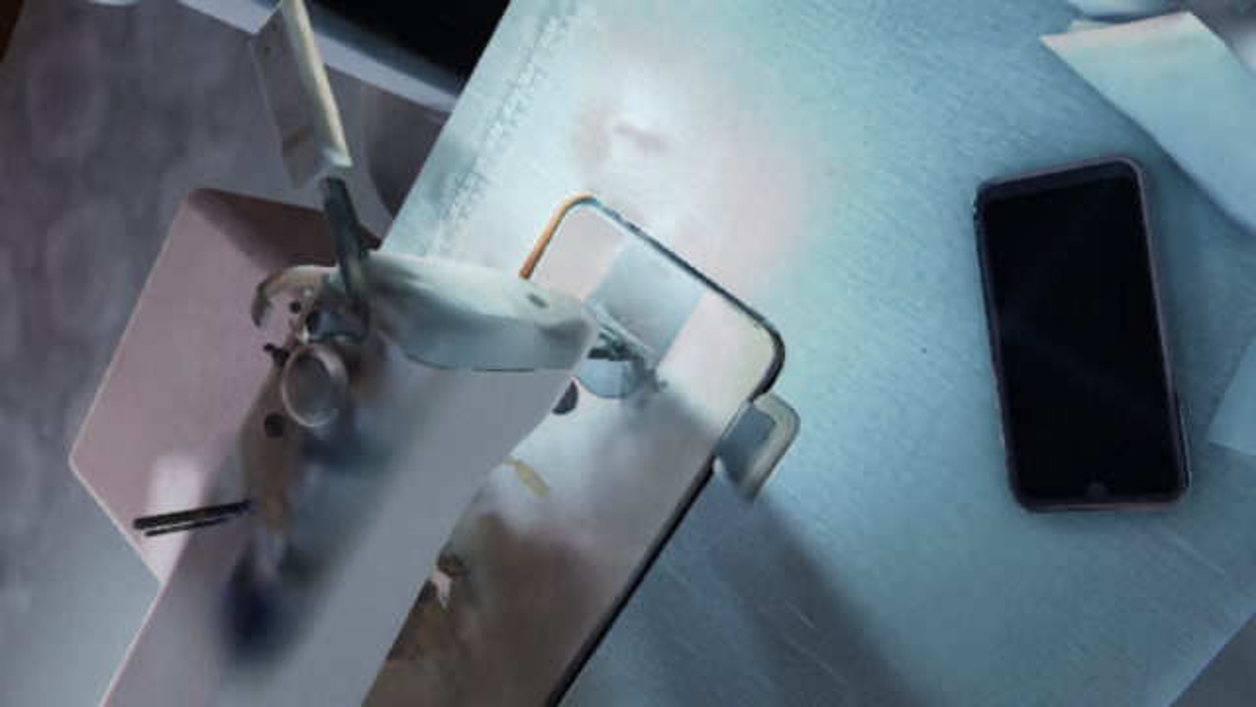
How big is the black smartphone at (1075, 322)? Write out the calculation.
True size ≈ 16.9 cm
Opposite edges: (1053, 165), (1103, 510)
Apparent size = √((1103 − 1053)² + (510 − 165)²) = 349 px
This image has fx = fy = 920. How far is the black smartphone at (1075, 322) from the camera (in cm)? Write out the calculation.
Depth = focal length × true size / apparent size = 920 × 16.9 / 349 = 44.6 cm
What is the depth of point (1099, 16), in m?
0.45
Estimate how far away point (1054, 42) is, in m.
0.45
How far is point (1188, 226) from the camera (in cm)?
43.5
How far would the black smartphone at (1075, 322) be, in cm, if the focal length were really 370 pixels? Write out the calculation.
Depth = focal length × true size / apparent size = 370 × 16.9 / 349 = 17.9 cm
